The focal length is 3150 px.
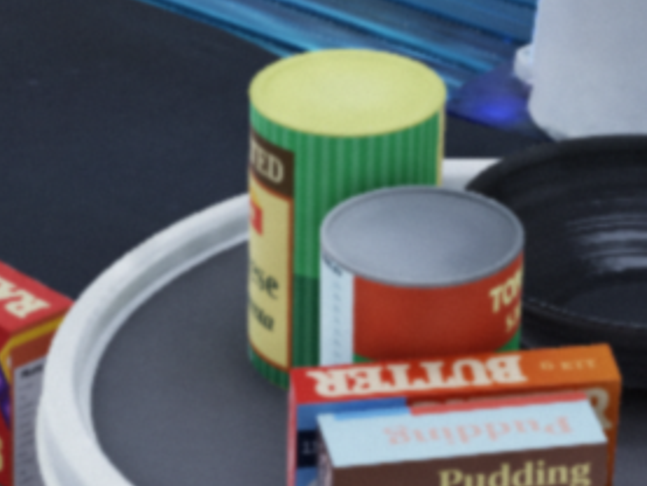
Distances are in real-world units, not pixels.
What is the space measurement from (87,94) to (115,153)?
73 mm

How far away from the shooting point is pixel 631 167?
1133mm

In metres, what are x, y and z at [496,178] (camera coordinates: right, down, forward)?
(0.061, -0.023, 1.112)

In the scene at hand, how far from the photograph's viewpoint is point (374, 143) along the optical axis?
3.311 ft

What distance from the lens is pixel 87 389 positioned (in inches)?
41.70

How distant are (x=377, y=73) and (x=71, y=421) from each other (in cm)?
15.4

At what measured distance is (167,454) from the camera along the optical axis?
1.023 meters

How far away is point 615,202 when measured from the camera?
113.3 cm

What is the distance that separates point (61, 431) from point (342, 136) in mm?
131

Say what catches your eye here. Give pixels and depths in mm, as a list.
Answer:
- butter box [479,370]: 966 mm
- can [465,290]: 965 mm

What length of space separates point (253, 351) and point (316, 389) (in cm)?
11.5

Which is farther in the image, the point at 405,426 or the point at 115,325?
the point at 115,325

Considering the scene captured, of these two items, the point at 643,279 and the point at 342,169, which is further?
the point at 643,279

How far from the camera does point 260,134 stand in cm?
102.5

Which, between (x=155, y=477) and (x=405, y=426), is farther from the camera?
(x=155, y=477)

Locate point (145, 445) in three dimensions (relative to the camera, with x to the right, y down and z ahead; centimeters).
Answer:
(-5.8, 6.6, 102.8)

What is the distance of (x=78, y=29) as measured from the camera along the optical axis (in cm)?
175.0

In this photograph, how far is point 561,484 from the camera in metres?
0.940
